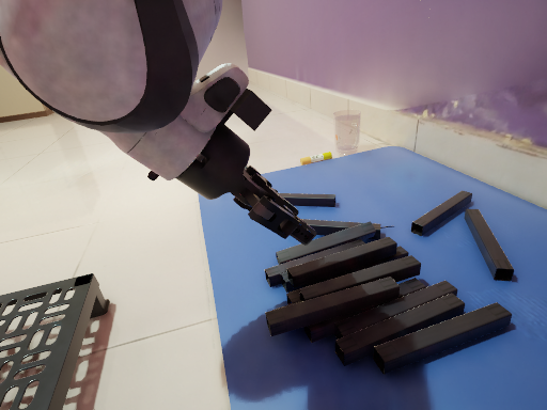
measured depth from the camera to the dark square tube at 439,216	57.5 centimeters
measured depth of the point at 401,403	32.0 centimeters
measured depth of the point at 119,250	63.4 centimeters
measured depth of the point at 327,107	140.9 centimeters
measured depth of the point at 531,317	39.2 centimeters
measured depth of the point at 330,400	32.9 centimeters
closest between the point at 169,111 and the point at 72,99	the point at 72,99
